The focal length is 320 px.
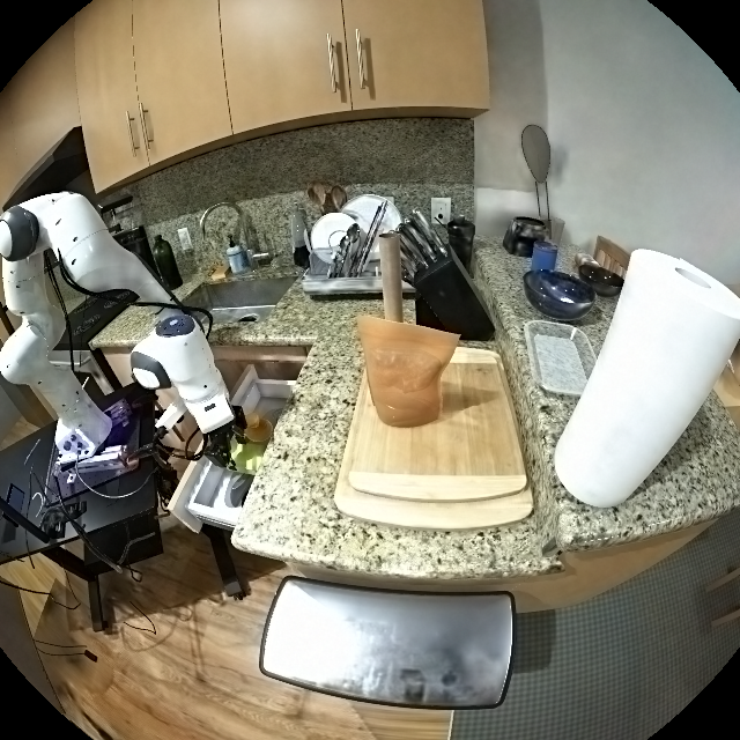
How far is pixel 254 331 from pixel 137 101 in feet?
3.44

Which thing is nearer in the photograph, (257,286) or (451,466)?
(451,466)

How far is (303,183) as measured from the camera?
112.0cm

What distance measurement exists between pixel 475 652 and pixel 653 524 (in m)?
0.39

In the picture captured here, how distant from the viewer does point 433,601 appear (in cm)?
49.4

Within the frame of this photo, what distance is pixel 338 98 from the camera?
677mm

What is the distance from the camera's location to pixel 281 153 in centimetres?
104.0

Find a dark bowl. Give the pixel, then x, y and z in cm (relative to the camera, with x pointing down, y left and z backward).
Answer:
[557,302], at (-14.1, -39.2, -57.6)

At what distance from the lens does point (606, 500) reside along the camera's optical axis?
289 millimetres

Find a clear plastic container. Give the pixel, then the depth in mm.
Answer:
[569, 359], 529 mm

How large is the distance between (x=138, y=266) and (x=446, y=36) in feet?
3.16

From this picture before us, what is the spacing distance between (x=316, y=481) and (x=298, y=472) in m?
0.04

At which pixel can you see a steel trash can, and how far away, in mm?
(392, 656), 413 mm

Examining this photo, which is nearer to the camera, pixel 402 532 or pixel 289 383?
pixel 402 532

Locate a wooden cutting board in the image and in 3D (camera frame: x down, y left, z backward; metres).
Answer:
(473, 458), at (0.143, -0.168, -0.484)

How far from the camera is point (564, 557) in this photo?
40.3 centimetres

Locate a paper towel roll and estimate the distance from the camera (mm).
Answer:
(642,365), 206 mm

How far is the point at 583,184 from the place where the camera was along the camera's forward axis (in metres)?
0.94

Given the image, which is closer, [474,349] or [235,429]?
[235,429]

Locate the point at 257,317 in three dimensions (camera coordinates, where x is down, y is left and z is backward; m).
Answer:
(-0.230, 0.493, -1.322)

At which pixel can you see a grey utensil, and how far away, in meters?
(532, 133), 0.853 meters

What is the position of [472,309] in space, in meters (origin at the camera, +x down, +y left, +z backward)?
(-0.146, -0.246, -0.729)

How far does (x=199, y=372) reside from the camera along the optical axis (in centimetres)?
47.5
